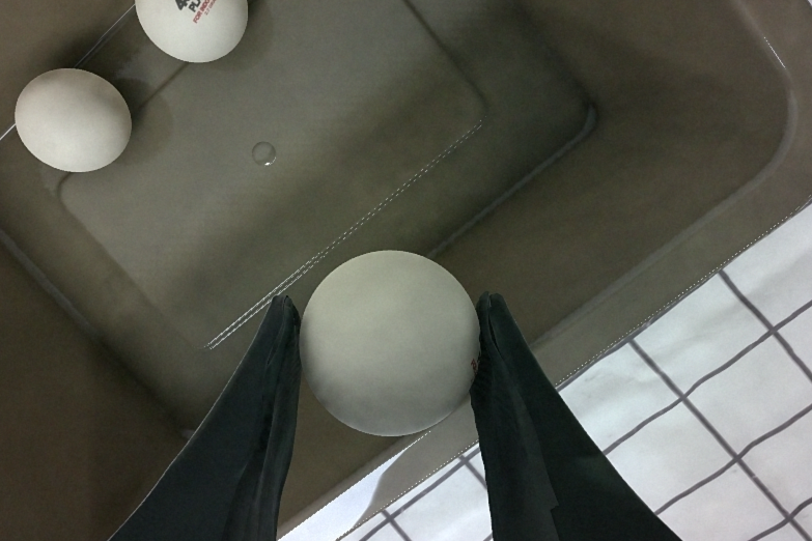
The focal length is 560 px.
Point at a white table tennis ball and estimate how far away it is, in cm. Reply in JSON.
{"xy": [403, 320], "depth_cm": 10.6}
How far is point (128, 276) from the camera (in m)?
0.253
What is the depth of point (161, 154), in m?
0.242
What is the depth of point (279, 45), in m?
0.231
